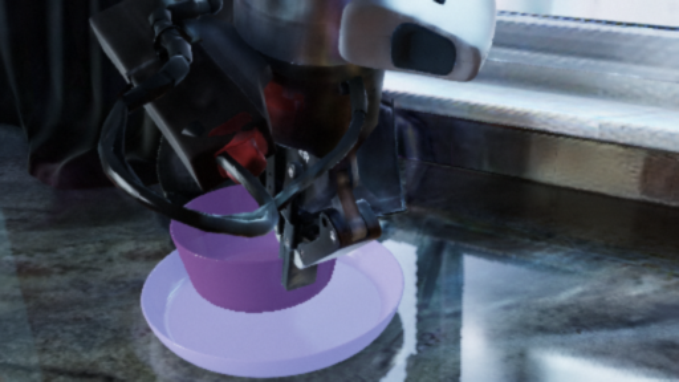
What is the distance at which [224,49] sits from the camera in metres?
0.41

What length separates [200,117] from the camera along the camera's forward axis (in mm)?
373

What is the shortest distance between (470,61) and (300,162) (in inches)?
4.82

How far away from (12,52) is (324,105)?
2.073 ft

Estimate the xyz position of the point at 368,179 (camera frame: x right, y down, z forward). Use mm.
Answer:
(25, -10, 778)

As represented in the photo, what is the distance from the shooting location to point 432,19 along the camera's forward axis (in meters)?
0.40

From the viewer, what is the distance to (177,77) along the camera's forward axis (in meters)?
0.37

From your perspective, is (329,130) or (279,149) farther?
(279,149)

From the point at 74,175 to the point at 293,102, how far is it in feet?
1.47

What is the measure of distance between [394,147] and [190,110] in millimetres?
435

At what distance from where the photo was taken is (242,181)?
1.158 ft

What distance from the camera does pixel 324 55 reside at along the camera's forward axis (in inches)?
16.04

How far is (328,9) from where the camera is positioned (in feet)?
1.29

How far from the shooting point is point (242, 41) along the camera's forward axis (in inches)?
16.96

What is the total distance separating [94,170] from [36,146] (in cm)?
9.1

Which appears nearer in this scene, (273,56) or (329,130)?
(273,56)

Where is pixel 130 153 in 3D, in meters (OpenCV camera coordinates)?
(-0.205, -0.037, 0.853)

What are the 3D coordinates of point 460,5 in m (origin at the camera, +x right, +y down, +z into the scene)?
(0.058, -0.089, 0.418)

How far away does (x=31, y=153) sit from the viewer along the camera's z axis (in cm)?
86.5

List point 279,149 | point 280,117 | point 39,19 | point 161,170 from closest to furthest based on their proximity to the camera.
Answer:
point 280,117, point 279,149, point 161,170, point 39,19

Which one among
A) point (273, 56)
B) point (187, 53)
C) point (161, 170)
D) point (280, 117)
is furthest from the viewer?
point (161, 170)

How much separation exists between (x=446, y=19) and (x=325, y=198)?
12.2cm
